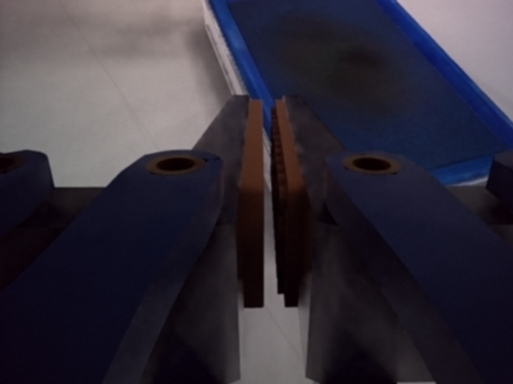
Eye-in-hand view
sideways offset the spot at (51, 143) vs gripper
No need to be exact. 8 centimetres left
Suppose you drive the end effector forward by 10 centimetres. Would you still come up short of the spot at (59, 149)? No
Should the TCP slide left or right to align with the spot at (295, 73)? Right
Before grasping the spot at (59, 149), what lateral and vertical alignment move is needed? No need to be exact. 8 centimetres left, 2 centimetres down
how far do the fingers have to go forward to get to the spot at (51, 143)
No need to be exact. ~5 centimetres
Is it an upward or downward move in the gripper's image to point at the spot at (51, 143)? Down
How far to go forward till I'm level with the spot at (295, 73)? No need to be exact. ~6 centimetres
